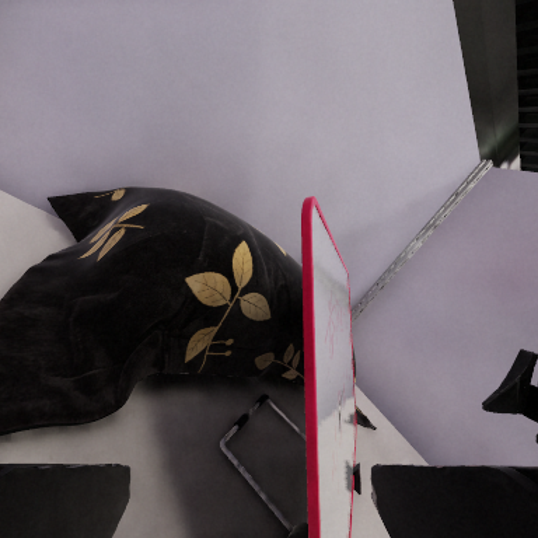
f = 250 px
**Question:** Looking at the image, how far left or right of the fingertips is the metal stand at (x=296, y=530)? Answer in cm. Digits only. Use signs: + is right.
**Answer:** +4

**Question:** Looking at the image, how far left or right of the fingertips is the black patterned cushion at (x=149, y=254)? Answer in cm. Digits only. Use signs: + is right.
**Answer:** -11

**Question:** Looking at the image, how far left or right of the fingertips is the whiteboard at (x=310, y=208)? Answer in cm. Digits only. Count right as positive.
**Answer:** +3

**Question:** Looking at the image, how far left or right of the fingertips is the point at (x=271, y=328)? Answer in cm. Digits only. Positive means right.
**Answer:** +3

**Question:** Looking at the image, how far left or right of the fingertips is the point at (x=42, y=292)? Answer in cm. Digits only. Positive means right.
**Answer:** -21

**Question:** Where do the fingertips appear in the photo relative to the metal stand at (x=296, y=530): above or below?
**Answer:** above

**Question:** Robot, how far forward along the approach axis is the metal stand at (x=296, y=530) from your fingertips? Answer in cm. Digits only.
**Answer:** 12

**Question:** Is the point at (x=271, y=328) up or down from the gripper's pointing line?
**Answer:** down

